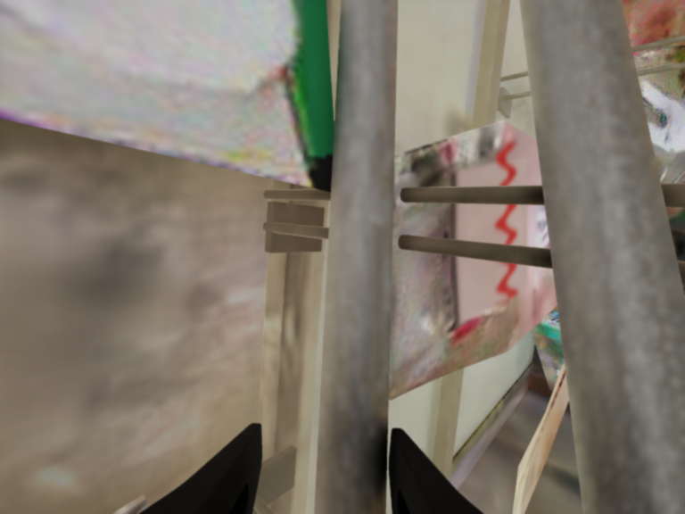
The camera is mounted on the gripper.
How far does the camera sit from the tan tag @ (548, 431) (millimetres)? Tell me briefly.
Maybe 188 mm.
How much is the distance from the tan tag @ (548, 431) to the grey ladle @ (344, 475) (millimetres)? Tell me briefly.
It comes to 154 mm.
Compute the norm of the vector from the spot at (182, 494) to the spot at (210, 47). In millimetres, please. Tell me briefly.
Around 88 mm.
